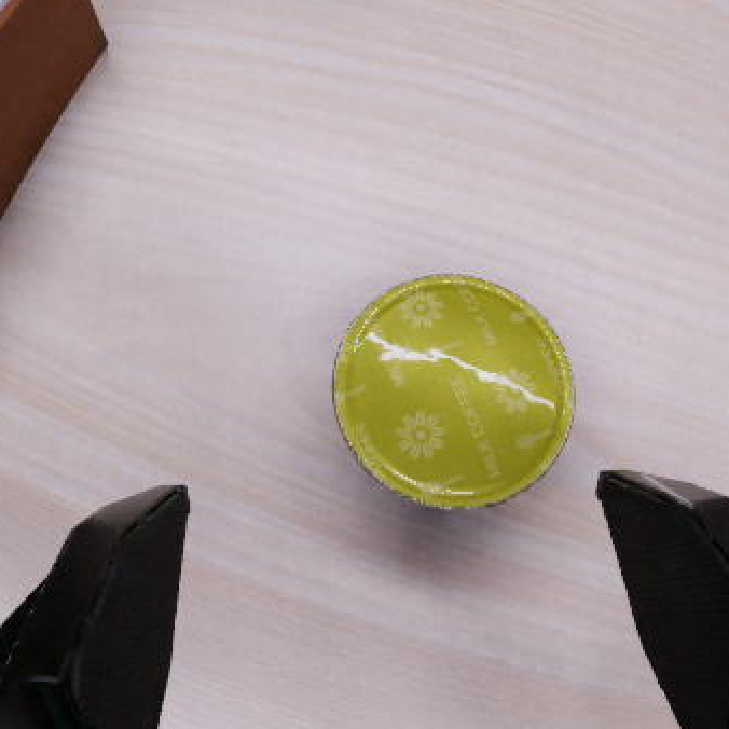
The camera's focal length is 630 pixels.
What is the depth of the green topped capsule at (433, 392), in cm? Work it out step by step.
True size ≈ 5.3 cm
Endpoints: (332, 392), (575, 392)
Apparent size = 575 - 332 = 243 px
Depth = focal length × true size / apparent size = 630 × 5.3 / 243 = 13.7 cm
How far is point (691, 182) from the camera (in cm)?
19.7
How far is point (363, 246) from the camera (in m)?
0.185
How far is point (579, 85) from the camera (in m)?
0.210
